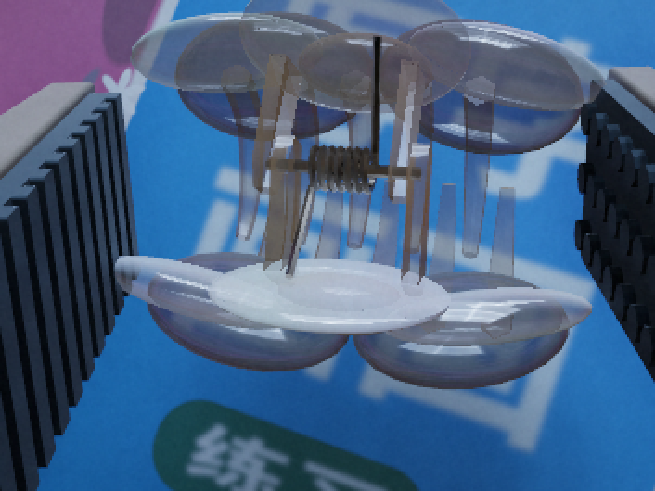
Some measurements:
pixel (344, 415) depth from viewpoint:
5.1 inches.
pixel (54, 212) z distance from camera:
3.0 inches.
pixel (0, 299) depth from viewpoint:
2.5 inches.
